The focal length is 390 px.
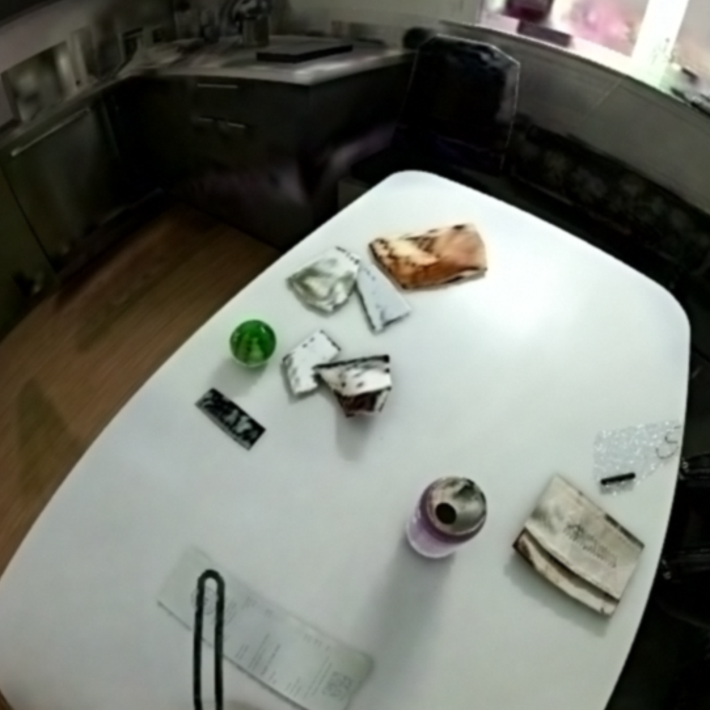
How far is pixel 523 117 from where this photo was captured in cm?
124.4

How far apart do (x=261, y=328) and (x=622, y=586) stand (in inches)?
22.81

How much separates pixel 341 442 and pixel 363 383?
80 mm

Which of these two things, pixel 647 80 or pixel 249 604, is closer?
pixel 249 604

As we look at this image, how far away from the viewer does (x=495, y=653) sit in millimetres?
325

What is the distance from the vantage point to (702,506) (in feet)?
1.423

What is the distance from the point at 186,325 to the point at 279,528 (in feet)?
4.462

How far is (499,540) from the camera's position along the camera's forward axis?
1.330 ft

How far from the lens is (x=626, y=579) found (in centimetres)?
34.4

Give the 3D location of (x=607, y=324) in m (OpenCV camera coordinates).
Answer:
(0.456, -0.064, 0.614)

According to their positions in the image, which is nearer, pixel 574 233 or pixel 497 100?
pixel 497 100

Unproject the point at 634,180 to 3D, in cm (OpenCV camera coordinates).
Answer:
(89.9, -61.0, 98.7)

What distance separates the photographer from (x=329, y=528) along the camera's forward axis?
1.382 feet

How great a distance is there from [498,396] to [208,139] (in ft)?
5.465

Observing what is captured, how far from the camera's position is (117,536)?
1.328 ft

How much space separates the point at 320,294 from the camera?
627 millimetres

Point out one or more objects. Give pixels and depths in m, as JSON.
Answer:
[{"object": "till receipt", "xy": [249, 637], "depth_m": 0.342}]

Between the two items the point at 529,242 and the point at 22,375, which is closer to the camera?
the point at 529,242
